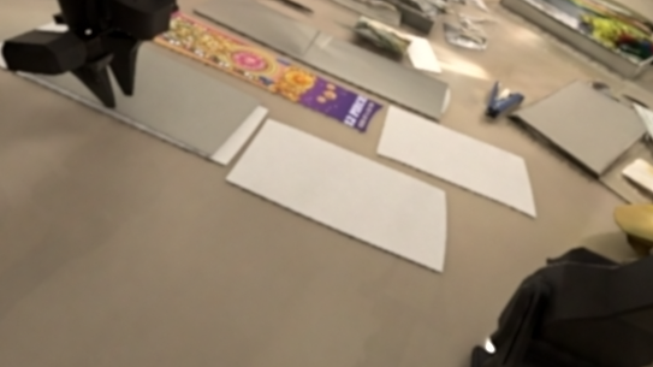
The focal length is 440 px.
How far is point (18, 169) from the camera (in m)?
0.422
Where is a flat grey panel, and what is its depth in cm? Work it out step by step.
Position in the image: (404, 90)
Edge pixels: (208, 0), (443, 101)
Apparent size = sqrt((443 - 208)^2 + (101 - 0)^2) = 256 px
Actual size: about 45.4 cm
Distance = focal length * actual size / apparent size = 440 * 45.4 / 256 = 78.0 cm
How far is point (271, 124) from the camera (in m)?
0.580
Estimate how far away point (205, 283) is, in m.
0.391
